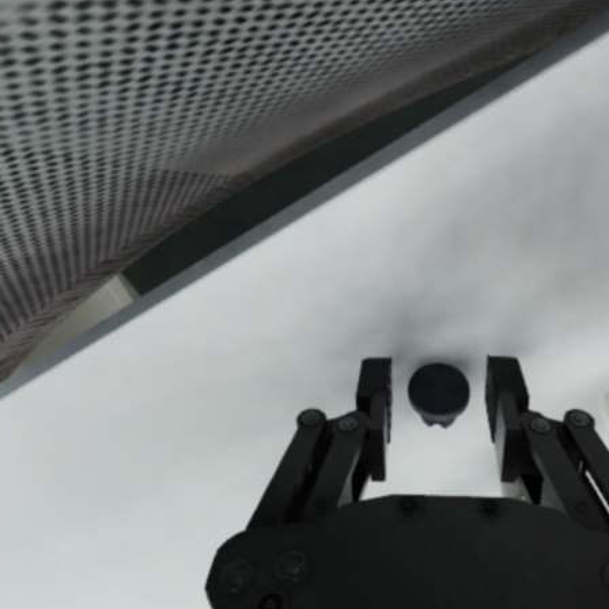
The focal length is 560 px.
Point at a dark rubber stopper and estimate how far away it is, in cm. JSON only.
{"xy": [450, 386], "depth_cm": 17.1}
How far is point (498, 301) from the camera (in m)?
0.17
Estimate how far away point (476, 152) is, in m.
0.15
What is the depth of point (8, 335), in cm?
25.5
